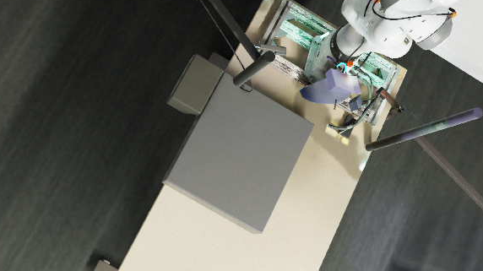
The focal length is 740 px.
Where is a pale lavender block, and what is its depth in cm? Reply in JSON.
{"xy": [335, 78], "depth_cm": 241.0}
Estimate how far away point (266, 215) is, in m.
2.42
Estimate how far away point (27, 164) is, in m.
3.26
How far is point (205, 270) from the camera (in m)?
2.42
